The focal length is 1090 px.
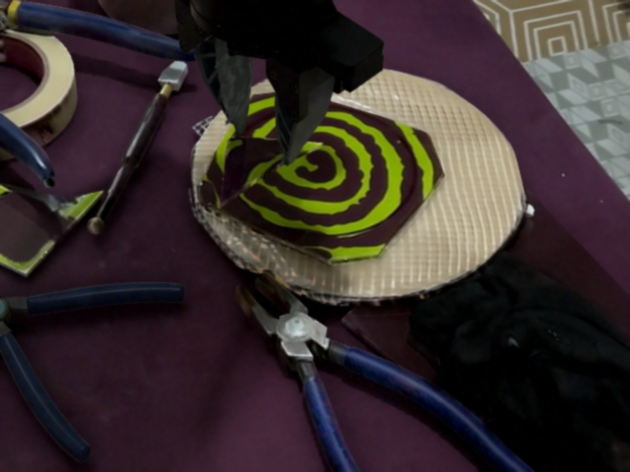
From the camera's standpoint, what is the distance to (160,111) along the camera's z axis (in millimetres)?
681

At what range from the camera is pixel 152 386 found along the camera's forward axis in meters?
0.562

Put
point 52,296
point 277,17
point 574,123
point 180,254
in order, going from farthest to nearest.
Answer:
point 574,123 > point 180,254 > point 52,296 > point 277,17

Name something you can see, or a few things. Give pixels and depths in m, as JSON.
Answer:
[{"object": "glass shard", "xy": [260, 156], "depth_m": 0.603}, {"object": "round board", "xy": [445, 243], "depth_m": 0.621}, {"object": "blue handled pliers", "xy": [22, 309], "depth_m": 0.573}]

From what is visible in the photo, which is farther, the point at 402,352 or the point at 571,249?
the point at 571,249

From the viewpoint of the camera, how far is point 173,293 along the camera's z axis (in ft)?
1.929

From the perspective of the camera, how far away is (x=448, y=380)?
21.92 inches

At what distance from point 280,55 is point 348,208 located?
5.25 inches

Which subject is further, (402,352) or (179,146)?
(179,146)

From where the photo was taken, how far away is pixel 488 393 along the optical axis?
1.798 ft

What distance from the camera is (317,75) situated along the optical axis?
528mm

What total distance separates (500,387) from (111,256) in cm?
22.9

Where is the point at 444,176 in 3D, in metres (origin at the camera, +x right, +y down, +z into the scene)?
(0.078, -0.036, 0.657)

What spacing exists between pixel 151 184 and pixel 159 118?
0.049m

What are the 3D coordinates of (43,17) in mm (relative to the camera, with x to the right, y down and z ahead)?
(-171, -138, 689)

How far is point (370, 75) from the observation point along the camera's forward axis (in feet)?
1.675

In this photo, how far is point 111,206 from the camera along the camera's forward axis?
63.0cm

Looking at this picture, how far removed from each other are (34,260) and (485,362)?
0.251m
